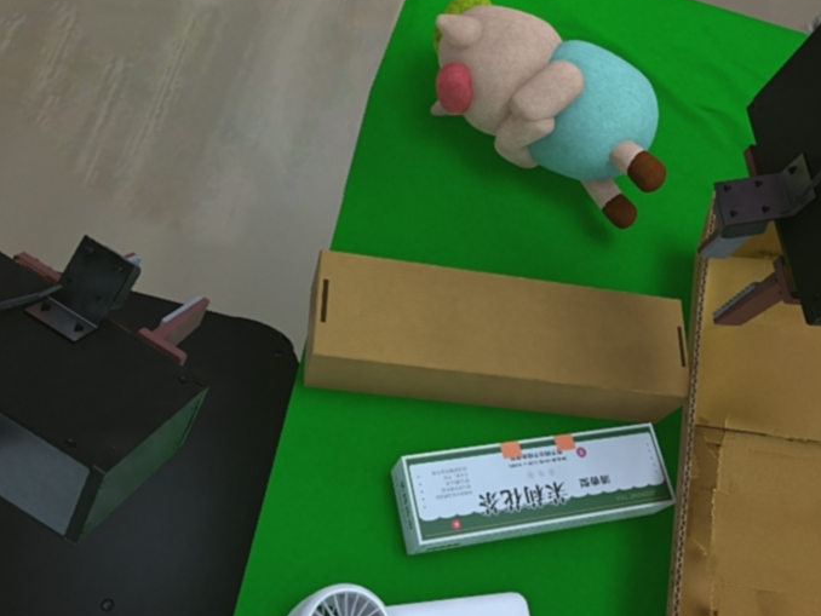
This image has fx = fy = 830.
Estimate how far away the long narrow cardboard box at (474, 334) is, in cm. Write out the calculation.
Physical size ≈ 26.8 cm
Endpoints: (309, 317), (687, 358)
Size in the image = √((687 - 309)² + (358 - 317)²) = 380 px
Depth = focal length × physical size / size in the image = 830 × 26.8 / 380 = 58.5 cm
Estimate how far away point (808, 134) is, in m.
0.42
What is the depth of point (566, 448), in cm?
56.6
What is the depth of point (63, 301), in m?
0.39
